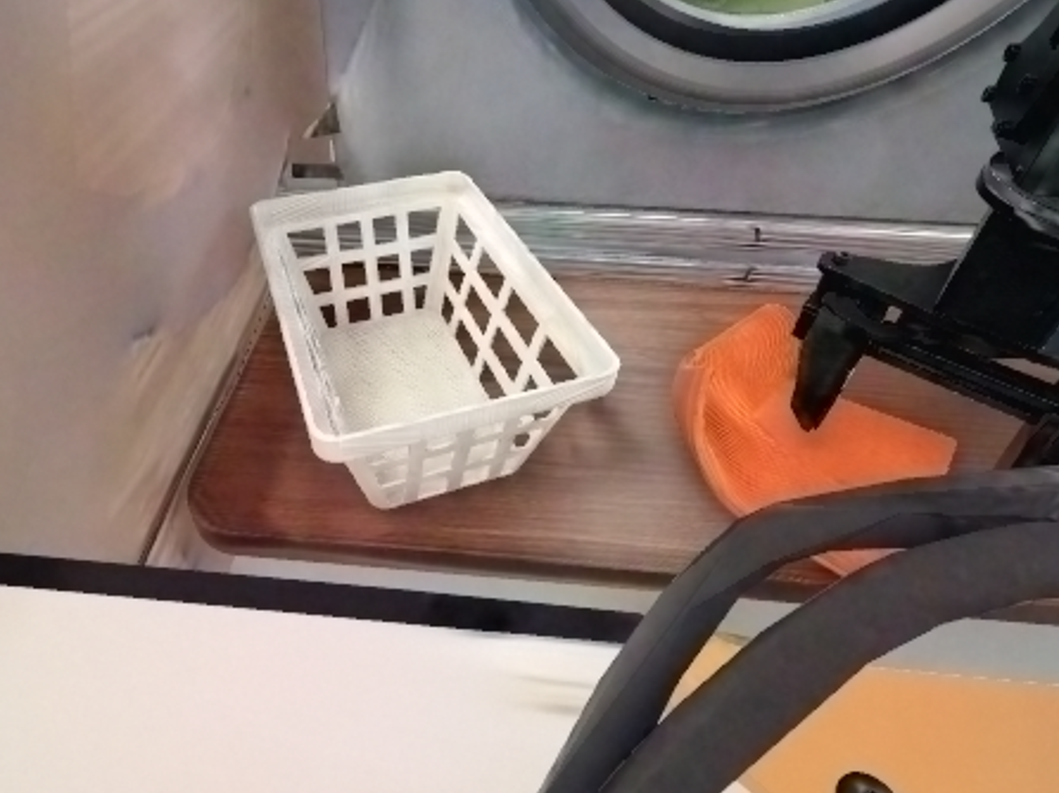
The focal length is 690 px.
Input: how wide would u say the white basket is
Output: ~10.1 cm
